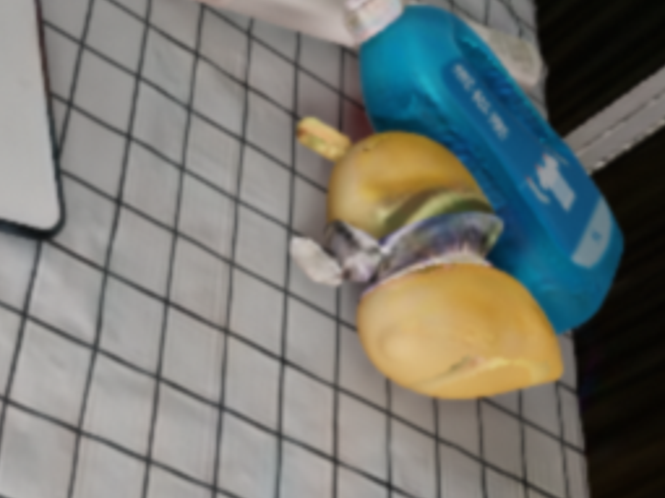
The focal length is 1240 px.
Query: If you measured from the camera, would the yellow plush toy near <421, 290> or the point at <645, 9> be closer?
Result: the yellow plush toy near <421, 290>
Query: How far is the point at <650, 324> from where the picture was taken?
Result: around 96.4 centimetres
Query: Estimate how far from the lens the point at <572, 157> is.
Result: around 86.9 centimetres
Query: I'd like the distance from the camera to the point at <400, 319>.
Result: around 67.8 centimetres
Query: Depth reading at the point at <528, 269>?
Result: around 80.1 centimetres
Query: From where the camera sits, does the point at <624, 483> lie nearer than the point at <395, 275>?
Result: no
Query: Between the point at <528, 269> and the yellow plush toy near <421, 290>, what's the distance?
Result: around 13.7 centimetres
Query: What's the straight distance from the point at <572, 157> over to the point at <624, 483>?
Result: around 24.1 centimetres
